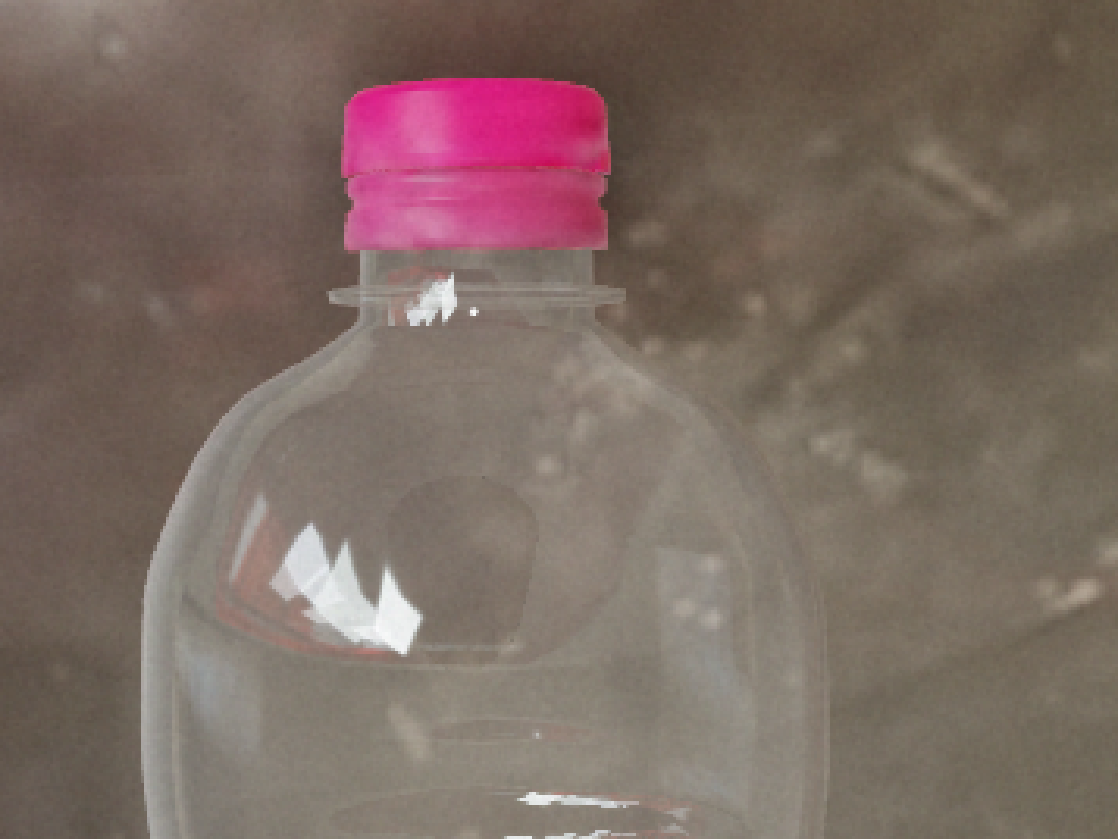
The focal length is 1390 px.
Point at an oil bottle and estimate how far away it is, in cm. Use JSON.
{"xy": [393, 774], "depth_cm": 11.5}
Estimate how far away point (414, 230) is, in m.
0.137
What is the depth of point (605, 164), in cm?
14.4
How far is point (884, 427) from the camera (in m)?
0.182
